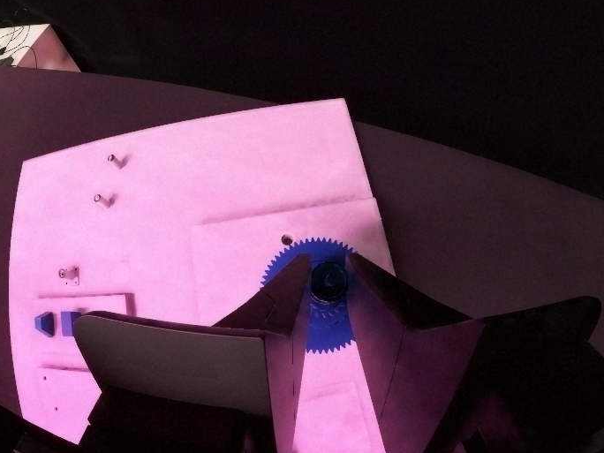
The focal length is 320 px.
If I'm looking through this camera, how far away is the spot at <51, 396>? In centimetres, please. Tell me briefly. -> The spot at <51, 396> sits 20 cm from the camera.
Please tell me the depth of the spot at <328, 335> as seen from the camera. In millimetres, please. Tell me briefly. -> The estimated depth of the spot at <328, 335> from the camera is 156 mm.
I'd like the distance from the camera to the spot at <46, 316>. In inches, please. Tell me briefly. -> Along the camera's viewing axis, the spot at <46, 316> is 8 in out.
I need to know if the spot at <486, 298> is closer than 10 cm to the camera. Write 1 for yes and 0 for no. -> 0
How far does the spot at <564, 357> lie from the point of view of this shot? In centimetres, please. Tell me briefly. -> In this image, the depth of the spot at <564, 357> is roughly 4 cm.
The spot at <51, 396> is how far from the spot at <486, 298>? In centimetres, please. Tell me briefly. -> Straight-line distance, the spot at <486, 298> to the spot at <51, 396>: 41 cm.
